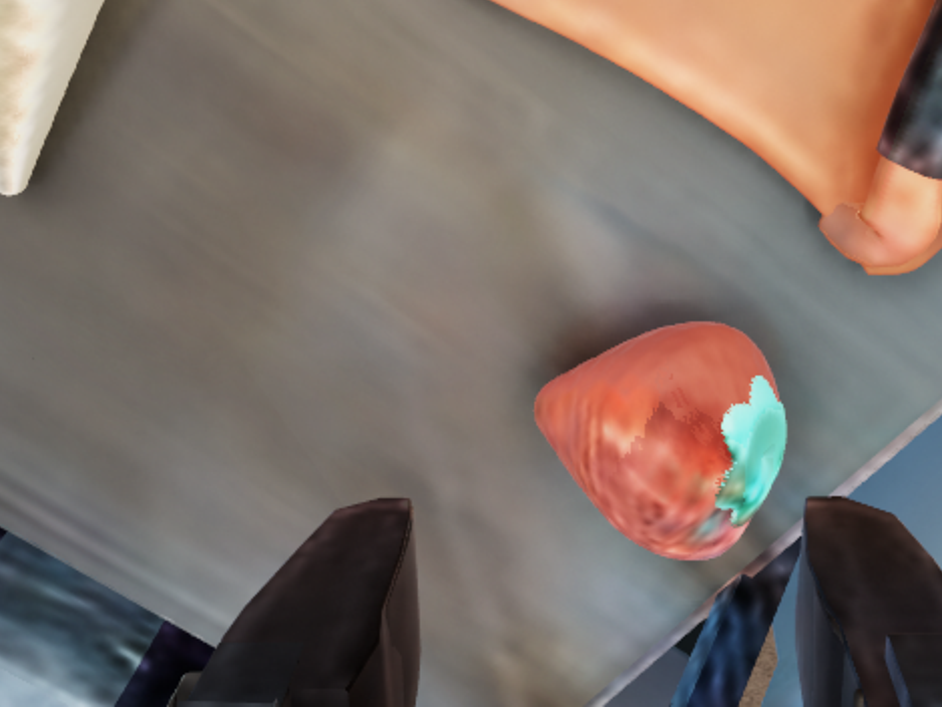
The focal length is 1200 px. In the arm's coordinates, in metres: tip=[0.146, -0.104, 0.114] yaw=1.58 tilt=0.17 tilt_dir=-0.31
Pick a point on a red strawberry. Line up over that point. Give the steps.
Red strawberry: at (675, 489)
Where the gripper would land: (619, 448)
Error right in the image: about 0.009 m
Error up in the image: about -0.004 m
Image right, in the arm's axes = (cos(yaw), sin(yaw)) = (cos(1.58), sin(1.58)) = (-0.009, 1.000)
Image up, in the arm's axes = (-sin(yaw), cos(yaw)) = (-1.000, -0.009)
Move = error right * image right + error up * image up = 0.009 * (-0.009, 1.000) + (-0.004) * (-1.000, -0.009) = (0.004, 0.009) m
New position = tip + move = (0.146, -0.104) + (0.004, 0.009) = (0.150, -0.095) m
Distance to move = sqrt(0.004^2 + 0.009^2) = 0.010 m
Lined up before the move (within 0.02 m)? 0.010 < 0.02, so yes
